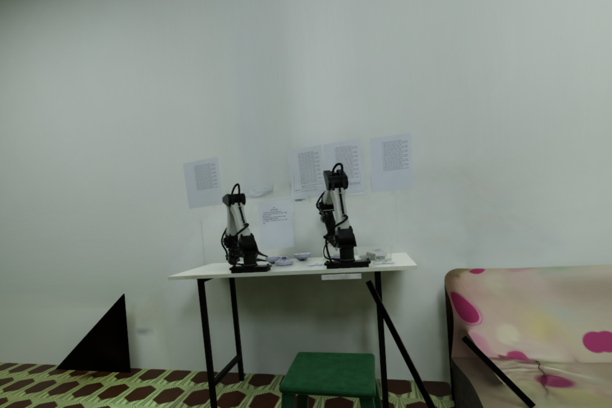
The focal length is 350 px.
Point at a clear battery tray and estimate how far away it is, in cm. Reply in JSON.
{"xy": [385, 253], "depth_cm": 162.4}
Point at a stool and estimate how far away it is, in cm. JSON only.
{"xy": [352, 377], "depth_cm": 112.2}
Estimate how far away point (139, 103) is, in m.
2.30
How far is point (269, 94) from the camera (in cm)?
205.2
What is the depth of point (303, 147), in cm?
202.9
